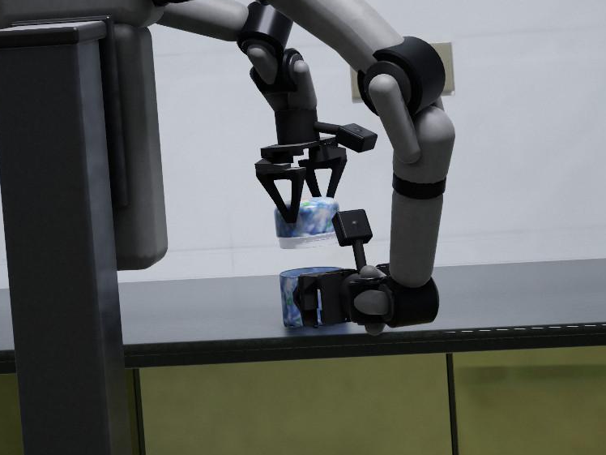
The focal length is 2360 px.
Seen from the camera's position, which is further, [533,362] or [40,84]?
[533,362]

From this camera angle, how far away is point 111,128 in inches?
107.16

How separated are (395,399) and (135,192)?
554 millimetres

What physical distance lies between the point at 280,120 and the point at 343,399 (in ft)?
1.237

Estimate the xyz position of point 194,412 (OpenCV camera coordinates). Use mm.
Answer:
(-144, 246, 3149)

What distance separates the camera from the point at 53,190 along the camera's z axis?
8.599 ft

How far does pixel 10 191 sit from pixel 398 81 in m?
0.470

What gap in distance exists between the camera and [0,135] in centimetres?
262.3

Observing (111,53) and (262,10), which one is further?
(262,10)

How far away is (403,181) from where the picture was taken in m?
2.797

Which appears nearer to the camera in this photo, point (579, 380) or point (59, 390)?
point (59, 390)

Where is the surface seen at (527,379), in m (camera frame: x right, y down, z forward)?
(0.293, 0.198, 3.086)

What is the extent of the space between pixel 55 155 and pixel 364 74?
394 mm

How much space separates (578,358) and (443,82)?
0.486m

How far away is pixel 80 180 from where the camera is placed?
2.614m

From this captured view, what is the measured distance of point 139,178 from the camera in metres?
2.745

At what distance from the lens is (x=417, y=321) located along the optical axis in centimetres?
288.0

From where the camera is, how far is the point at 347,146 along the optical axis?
307.8 centimetres

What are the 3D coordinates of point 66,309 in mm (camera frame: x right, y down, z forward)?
(-264, 91, 2637)

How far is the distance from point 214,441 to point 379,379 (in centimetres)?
23.8

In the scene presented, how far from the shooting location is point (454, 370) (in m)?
3.096
